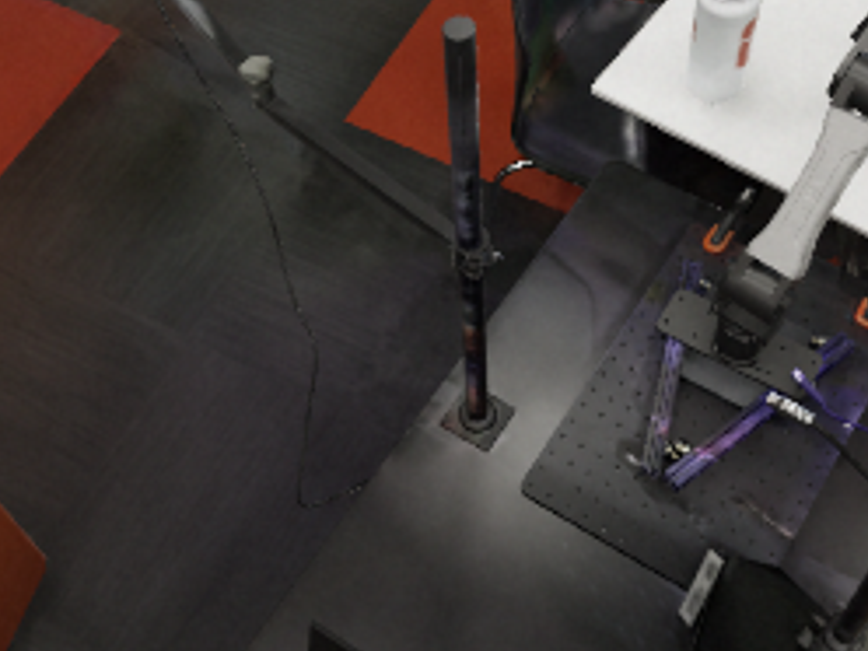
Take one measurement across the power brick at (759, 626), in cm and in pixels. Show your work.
True size ≈ 14.0 cm
Opposite edges: (689, 591), (807, 650)
Size in the image = √((807 − 689)² + (650 − 591)²) = 132 px
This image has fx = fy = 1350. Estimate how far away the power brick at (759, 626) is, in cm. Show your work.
Distance = focal length × true size ÷ size in the image = 1350 × 14.0 ÷ 132 = 143.2 cm
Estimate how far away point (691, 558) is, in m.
1.58
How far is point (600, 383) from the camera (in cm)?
170.4
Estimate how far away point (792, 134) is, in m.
2.00
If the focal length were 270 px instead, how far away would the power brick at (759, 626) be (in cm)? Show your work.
Distance = focal length × true size ÷ size in the image = 270 × 14.0 ÷ 132 = 28.6 cm
